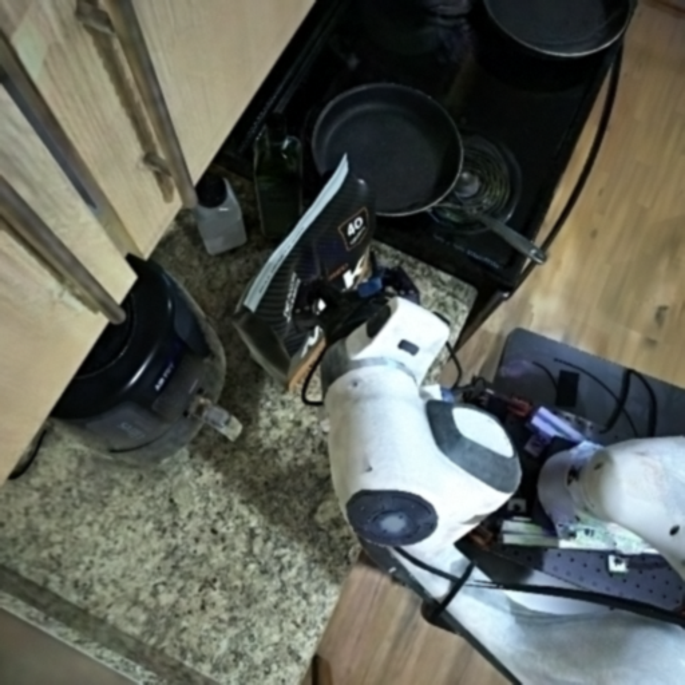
(1) So how far away from us is the dark glass bottle located at column 277, row 196 in this picture? Report lengths in m.
Solution: 0.985 metres
(2) What's the distance from my viewpoint to the surface at column 583, row 447? Report lengths in m.
Solution: 1.069 metres
(3) What is the depth value of the fryer drawer located at column 182, row 430? Report lengths in m.
Solution: 0.914 metres
(4) So how far away from us is the frying pan located at column 404, row 166 in this picture? Report lengths in m.
Solution: 1.122 metres
(5) Compute the depth of the surface at column 674, row 355 in camera coordinates. Report lengths in m.
Solution: 2.110 metres
